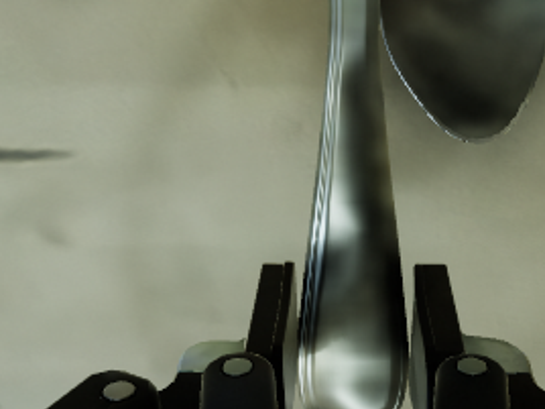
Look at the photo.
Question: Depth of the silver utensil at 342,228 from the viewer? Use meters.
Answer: 0.186 meters

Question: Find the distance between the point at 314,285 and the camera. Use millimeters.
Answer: 193 millimeters

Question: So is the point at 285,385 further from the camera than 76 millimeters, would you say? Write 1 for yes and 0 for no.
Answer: 1

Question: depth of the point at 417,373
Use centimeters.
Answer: 17.7 centimeters

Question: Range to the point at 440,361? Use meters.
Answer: 0.162 meters

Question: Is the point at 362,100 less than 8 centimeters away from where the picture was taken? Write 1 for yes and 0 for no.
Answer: 0

